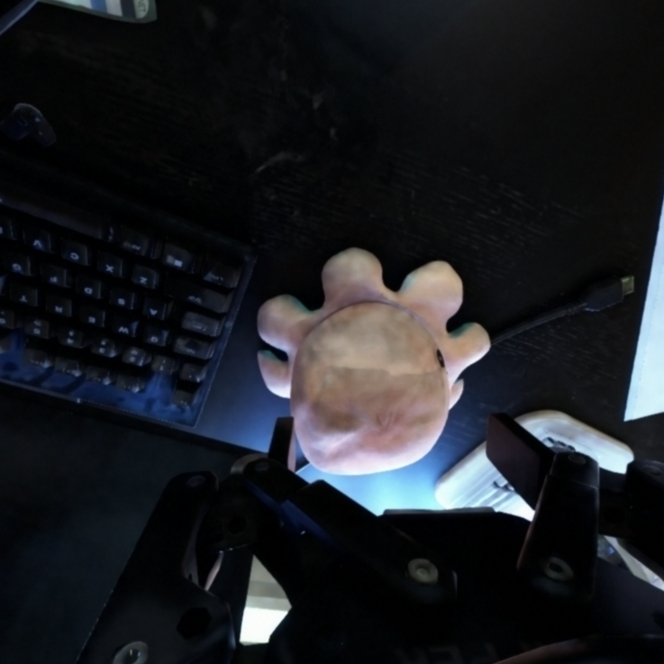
### Camera-to-black computer keyboard seen at [117, 285] range?
roughly 211 millimetres

### Estimate the true distance between the surface at [313, 34] and the black computer keyboard seen at [117, 285].
roughly 174 millimetres

### From the camera's point of view, is the surface at [238, 150] more than 100 millimetres away?
yes

### Any idea how far the surface at [597, 59] is from the cable seen at [608, 295]?
roughly 151 millimetres

### Which would the camera see as farther away: the surface at [420, 534] or the cable seen at [608, 295]?
the cable seen at [608, 295]

### Camera distance of the surface at [358, 97]?
roughly 193 millimetres

